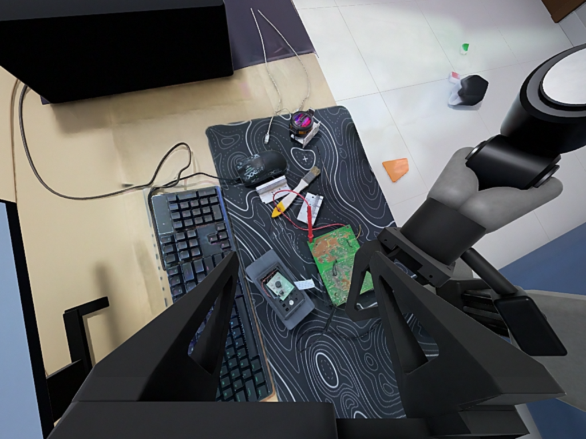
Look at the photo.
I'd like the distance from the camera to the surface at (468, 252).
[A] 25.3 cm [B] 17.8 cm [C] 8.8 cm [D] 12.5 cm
B
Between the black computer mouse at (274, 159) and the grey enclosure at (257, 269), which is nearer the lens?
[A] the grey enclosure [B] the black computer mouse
A
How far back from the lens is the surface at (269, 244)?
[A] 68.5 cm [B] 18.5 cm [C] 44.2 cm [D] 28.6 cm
C
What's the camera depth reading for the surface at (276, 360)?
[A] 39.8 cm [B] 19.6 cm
A
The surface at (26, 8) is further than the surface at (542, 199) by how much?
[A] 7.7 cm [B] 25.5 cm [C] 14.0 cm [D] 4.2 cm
C
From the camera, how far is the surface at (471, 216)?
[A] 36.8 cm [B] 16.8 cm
B
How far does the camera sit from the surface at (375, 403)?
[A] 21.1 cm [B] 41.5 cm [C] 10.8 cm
B
